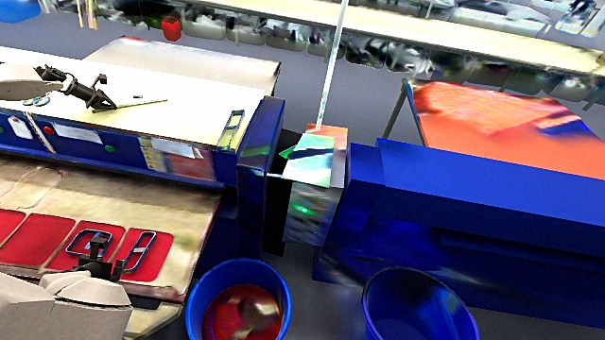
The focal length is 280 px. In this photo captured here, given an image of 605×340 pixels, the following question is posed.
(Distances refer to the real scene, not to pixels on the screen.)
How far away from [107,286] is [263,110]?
3.707 feet

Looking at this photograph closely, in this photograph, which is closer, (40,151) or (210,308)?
(40,151)

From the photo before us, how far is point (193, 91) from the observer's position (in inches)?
54.24

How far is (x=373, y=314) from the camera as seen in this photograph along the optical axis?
182.6cm

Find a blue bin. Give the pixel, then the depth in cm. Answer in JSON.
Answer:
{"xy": [258, 272], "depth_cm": 162.7}

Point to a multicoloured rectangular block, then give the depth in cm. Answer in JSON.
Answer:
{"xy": [319, 160], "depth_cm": 123.8}

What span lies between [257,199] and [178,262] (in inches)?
16.10

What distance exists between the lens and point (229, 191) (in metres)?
1.498

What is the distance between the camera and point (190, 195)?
136.1 cm

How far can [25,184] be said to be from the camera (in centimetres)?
127.3

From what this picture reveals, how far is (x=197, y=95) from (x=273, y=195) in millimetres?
618

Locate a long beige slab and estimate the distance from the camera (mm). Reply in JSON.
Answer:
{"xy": [43, 241], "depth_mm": 1110}

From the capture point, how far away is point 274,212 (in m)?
1.437

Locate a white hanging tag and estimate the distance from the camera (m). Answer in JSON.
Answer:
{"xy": [20, 130], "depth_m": 1.175}

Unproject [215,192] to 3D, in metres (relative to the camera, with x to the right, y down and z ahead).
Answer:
(-0.442, 0.112, 1.394)

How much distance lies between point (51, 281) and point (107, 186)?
0.824 meters

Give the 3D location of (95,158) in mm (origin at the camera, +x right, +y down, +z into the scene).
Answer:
(-949, -54, 1262)

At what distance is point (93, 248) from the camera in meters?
0.853

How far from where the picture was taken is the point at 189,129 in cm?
116.3

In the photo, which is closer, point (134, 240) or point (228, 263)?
point (134, 240)

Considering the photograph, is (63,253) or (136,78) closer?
(63,253)
